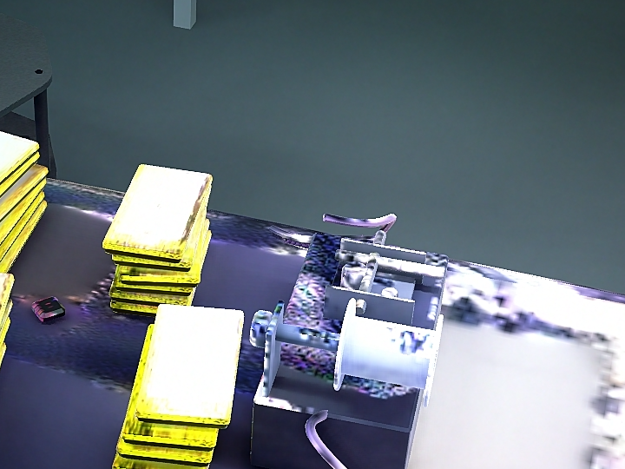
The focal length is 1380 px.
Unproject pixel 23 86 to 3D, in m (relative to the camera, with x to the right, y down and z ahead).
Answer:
(-0.420, -0.215, 2.006)

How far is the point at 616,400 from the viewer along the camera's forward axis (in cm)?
101.6

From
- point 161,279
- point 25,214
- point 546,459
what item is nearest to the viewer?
point 546,459

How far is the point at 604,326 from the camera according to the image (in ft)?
3.567

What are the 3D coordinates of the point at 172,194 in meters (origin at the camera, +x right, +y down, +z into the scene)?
(-0.109, -0.031, 1.071)

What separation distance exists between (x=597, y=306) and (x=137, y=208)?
1.229ft

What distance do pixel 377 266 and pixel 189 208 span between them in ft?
0.522

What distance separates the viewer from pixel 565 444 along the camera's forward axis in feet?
3.198

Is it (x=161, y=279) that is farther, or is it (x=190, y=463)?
(x=161, y=279)

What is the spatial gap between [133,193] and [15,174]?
0.342ft

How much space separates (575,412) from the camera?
100.3 cm

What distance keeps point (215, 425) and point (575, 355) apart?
320 millimetres

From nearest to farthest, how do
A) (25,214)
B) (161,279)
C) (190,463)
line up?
(190,463)
(161,279)
(25,214)

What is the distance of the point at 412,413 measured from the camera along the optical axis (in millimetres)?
902

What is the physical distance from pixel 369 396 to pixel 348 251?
0.439 ft

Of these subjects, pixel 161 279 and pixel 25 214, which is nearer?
pixel 161 279

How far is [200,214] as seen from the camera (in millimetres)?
1073

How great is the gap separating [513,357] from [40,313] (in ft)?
1.181

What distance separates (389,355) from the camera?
2.841 feet

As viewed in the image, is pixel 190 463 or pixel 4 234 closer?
pixel 190 463

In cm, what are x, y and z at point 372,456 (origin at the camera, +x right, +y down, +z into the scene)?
(4.0, 14.6, 90.7)

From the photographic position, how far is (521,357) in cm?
104.9

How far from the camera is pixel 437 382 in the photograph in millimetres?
1019
